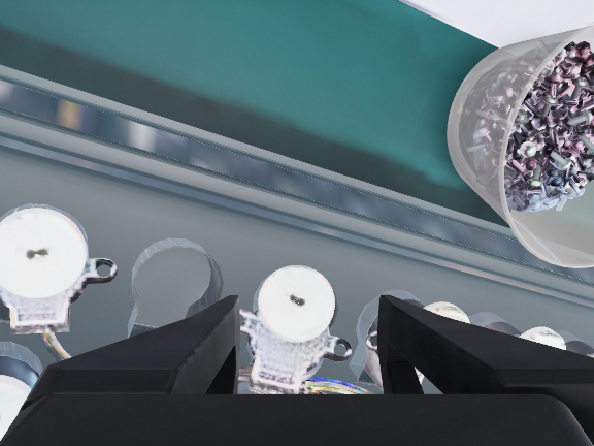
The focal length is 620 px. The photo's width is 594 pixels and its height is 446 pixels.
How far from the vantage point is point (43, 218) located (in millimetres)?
141

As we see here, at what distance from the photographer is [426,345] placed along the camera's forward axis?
0.371 feet

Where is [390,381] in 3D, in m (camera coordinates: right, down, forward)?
(0.021, 0.037, 0.143)

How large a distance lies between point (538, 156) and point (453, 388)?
4.86 inches

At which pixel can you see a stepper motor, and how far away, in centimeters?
[299,331], 17.2 centimeters

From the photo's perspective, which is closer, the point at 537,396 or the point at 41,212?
the point at 537,396

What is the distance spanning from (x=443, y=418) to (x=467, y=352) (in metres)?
0.020

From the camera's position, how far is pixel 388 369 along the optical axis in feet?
0.475

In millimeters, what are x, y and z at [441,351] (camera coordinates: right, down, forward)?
(24, 22, 104)

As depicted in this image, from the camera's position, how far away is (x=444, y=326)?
0.369 ft

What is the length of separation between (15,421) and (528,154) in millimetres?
163

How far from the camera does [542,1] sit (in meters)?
0.203

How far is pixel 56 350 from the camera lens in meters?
0.166

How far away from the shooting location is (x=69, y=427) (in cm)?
7.3

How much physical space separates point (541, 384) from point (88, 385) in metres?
0.058

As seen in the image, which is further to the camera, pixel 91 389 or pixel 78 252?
pixel 78 252

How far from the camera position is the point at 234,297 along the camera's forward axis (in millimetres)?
149

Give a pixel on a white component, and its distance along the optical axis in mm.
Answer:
(34,272), 144 mm

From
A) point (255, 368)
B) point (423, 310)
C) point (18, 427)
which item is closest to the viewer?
point (18, 427)
